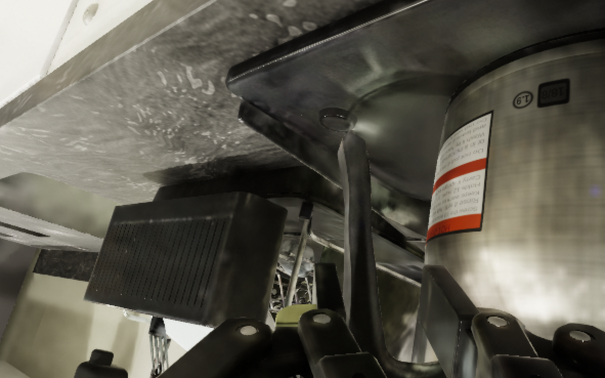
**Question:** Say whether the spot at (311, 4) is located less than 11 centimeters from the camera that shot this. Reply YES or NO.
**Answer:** NO

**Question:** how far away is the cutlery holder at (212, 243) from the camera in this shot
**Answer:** 39.6 centimeters

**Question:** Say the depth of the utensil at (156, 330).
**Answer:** 48.8 centimeters

